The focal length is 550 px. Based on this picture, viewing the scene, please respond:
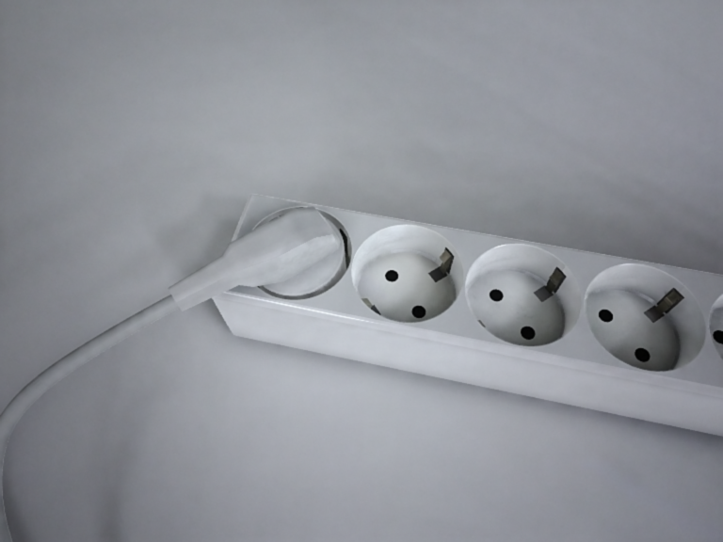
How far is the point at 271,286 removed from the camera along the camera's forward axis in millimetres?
201

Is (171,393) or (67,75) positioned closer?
(171,393)

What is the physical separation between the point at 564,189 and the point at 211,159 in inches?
6.99

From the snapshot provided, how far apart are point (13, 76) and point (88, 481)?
0.239 m

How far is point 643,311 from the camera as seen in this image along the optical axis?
0.697 feet

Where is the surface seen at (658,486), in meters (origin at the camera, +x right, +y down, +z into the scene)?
(0.110, 0.080, 0.204)

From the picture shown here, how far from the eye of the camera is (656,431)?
0.701ft

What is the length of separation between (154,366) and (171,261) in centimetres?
5.1

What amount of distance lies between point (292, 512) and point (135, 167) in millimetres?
186

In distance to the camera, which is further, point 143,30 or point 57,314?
point 143,30

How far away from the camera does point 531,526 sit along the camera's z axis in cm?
19.8

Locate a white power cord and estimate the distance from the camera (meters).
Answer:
[110,339], 0.176 meters

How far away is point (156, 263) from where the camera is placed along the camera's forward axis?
254 mm

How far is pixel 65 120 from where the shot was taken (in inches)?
11.76

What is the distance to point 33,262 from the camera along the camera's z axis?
0.256 metres

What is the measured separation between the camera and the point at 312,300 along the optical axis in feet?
0.648

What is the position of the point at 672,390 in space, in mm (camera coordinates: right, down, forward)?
(103, 39, 183)

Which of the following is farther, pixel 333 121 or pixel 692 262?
pixel 333 121
